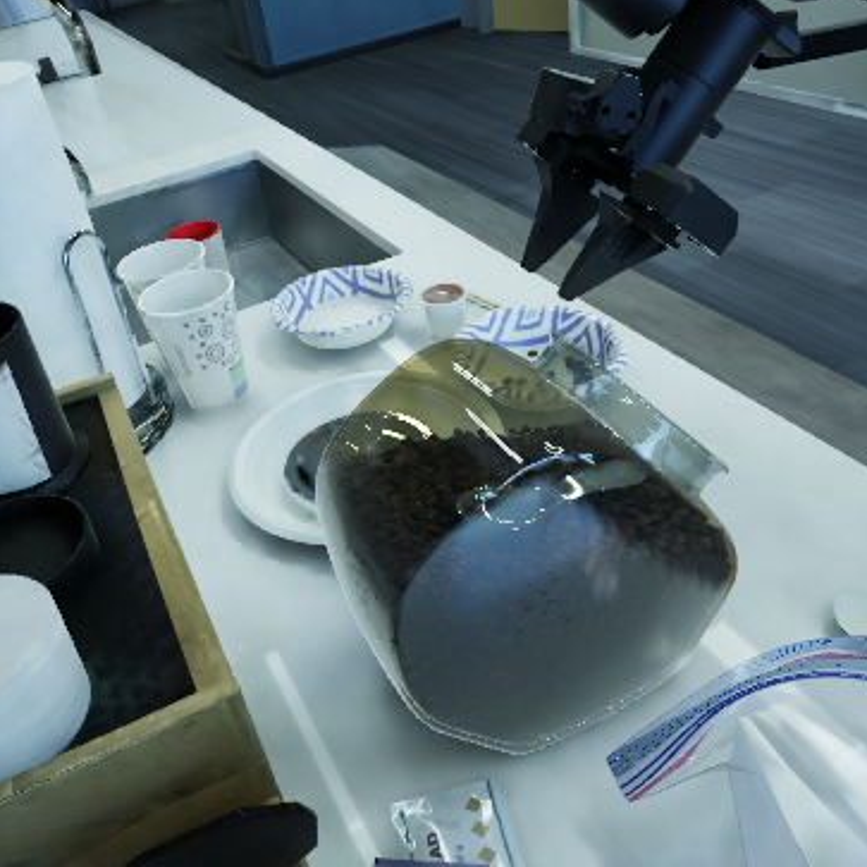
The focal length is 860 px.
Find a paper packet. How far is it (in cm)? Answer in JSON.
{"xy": [476, 827], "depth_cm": 44.6}
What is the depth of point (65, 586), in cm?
35.6
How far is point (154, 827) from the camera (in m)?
0.314
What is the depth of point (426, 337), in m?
0.874
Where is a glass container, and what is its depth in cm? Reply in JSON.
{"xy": [447, 536], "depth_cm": 39.1}
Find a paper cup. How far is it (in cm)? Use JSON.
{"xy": [211, 340], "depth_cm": 77.3}
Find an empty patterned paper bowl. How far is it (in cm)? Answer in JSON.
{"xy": [318, 318], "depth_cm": 94.0}
